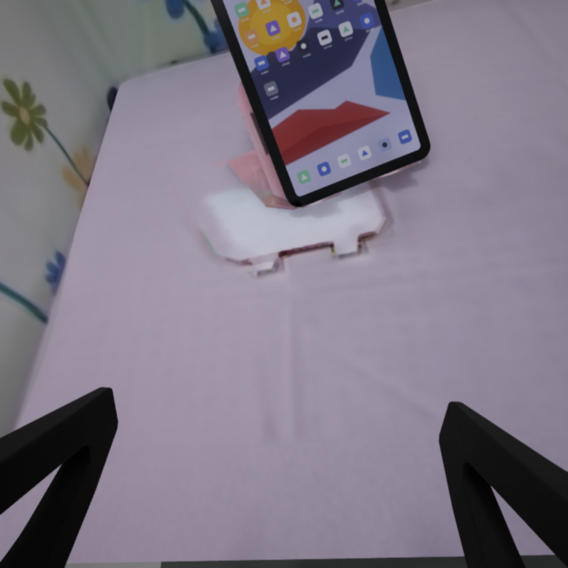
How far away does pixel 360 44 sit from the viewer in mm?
344

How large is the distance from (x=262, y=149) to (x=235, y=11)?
0.372 ft

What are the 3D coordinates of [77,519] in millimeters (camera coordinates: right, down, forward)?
(-48, 55, 93)

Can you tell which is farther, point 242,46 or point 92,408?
point 242,46

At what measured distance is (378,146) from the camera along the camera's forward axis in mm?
357

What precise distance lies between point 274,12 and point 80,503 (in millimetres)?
375

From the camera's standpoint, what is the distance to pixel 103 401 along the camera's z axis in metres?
0.10

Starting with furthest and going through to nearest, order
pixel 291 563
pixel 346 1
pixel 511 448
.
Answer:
pixel 291 563
pixel 346 1
pixel 511 448

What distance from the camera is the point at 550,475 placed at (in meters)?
0.07

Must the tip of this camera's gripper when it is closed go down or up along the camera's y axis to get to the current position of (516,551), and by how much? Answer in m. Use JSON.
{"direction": "down", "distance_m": 0.021}

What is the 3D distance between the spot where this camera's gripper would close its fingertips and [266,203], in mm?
299

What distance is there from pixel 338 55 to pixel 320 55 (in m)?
0.01

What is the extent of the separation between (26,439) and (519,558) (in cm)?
10.2

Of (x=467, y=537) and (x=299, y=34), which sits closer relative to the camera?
(x=467, y=537)

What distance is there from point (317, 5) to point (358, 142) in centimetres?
11.8

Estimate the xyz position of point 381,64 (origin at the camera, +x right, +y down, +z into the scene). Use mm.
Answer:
(85, -191, 347)

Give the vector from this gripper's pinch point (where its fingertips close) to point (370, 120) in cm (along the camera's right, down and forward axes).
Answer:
(7.8, -18.0, 24.5)

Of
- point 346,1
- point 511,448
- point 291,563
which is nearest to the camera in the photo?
point 511,448

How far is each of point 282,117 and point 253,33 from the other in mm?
72

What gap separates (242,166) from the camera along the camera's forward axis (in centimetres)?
42.3

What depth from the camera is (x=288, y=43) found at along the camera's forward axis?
1.119 feet

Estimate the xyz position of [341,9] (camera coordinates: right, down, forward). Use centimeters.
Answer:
(4.9, -23.4, 33.9)

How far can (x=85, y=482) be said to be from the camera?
95mm

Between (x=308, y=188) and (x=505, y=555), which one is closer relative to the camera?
(x=505, y=555)

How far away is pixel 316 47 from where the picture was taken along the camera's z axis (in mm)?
342

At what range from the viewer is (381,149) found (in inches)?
14.06

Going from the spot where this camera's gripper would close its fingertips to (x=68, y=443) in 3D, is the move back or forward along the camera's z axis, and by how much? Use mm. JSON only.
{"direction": "back", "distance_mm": 21}
